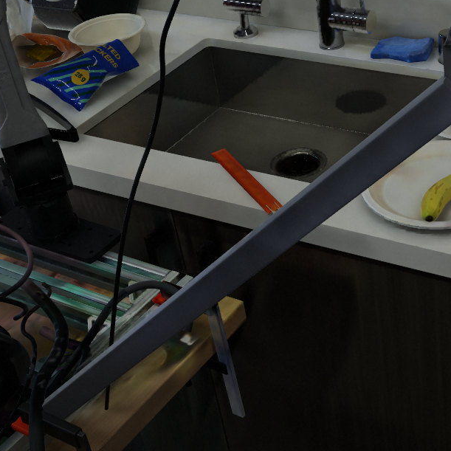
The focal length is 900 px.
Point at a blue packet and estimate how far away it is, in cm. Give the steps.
Position in the image: (80, 80)
Edge pixels: (56, 95), (131, 54)
Size in the image = sqrt((131 - 56)^2 + (95 - 54)^2) = 85 px
True size: about 16.2 cm
Distance = focal length * true size / size in the image = 900 * 16.2 / 85 = 171.5 cm
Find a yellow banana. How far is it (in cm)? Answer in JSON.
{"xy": [428, 207], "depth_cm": 122.8}
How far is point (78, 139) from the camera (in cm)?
153.8
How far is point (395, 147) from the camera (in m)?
0.640
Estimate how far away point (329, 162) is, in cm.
174.3
